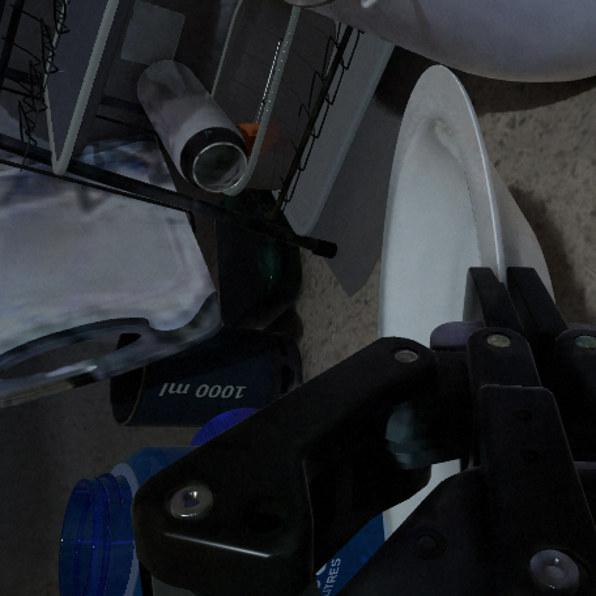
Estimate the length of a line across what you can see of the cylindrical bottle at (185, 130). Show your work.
True size: about 7.0 cm
Edge pixels: (164, 146), (219, 105)
Apparent size = sqrt((219 - 164)^2 + (146 - 105)^2) = 69 px
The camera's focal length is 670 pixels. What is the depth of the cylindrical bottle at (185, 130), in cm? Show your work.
Depth = focal length * true size / apparent size = 670 * 7.0 / 69 = 68.0 cm
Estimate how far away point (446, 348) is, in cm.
13.6
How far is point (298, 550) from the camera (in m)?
0.080
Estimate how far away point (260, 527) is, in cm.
8.5
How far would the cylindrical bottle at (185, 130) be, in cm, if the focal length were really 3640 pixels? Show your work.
Depth = focal length * true size / apparent size = 3640 * 7.0 / 69 = 369.3 cm
